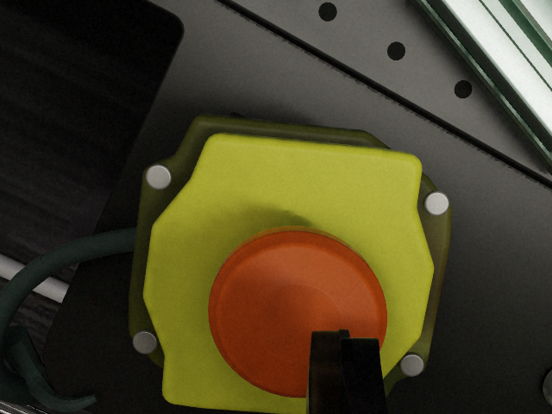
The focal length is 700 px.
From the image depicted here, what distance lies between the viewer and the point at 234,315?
0.160 metres

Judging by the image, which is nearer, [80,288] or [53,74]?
[80,288]

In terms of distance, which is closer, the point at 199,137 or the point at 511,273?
the point at 199,137

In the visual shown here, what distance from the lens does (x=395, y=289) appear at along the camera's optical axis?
7.47 inches

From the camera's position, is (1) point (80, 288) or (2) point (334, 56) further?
(1) point (80, 288)

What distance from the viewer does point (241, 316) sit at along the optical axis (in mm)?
160

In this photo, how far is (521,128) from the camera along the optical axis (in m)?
0.221

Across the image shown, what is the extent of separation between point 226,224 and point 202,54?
0.077m

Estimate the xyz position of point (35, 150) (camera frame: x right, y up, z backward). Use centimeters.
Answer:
(-36.9, 8.7, -108.8)

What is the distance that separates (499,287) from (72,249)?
0.152 metres

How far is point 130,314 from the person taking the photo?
20.3 centimetres

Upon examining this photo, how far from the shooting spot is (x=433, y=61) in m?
0.226

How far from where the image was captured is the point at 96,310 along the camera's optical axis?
0.834 feet

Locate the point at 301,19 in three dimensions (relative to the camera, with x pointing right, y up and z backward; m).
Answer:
(0.008, 0.060, -0.224)

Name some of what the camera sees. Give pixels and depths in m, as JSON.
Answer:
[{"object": "stop button", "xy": [231, 237], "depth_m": 0.187}]

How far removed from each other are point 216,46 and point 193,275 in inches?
3.45

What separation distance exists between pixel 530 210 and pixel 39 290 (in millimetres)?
969

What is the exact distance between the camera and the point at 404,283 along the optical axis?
7.46 inches
